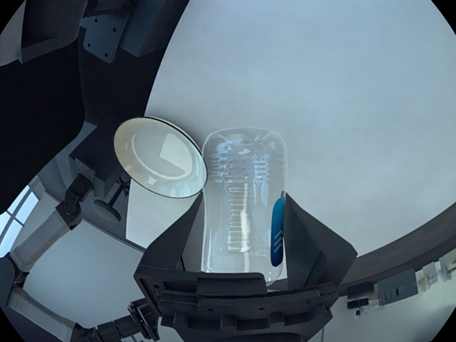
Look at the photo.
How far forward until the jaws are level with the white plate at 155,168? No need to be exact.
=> Moving straight along its axis, the tool tip reaches the level of the white plate at 155,168 after 19 centimetres.
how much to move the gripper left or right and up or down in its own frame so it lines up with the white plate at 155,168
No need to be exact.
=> The sideways and vertical offset from the gripper's axis to the white plate at 155,168 is 16 centimetres left and 5 centimetres down.
